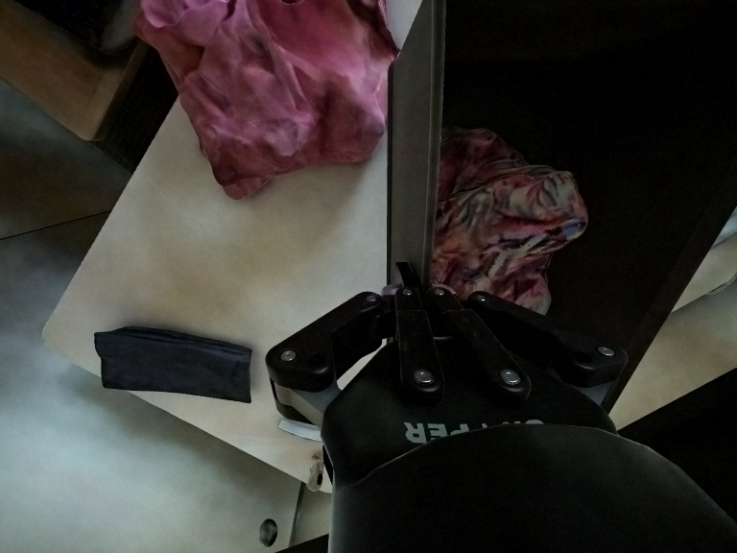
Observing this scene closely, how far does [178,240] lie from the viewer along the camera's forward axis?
398 mm

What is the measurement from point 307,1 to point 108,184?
1.327m

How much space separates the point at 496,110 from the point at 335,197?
8.46 inches

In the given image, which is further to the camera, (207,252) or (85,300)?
(85,300)

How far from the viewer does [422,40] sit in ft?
0.370

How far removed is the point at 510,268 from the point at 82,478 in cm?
89.5

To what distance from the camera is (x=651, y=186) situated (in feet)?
0.519

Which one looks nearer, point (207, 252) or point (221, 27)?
point (221, 27)

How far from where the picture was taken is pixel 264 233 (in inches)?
15.46

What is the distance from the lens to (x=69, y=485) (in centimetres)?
53.9

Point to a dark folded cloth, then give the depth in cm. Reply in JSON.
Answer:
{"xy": [205, 374], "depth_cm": 47.4}

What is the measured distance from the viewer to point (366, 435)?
6.8 centimetres

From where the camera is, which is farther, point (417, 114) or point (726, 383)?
point (726, 383)

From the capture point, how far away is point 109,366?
466 mm

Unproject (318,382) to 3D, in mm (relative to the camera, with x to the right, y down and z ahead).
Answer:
(-16, 34, 85)

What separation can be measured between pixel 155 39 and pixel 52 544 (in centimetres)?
82.9

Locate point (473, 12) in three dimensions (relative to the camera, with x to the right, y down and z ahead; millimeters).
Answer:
(48, -122, 123)

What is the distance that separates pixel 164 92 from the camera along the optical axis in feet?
3.582
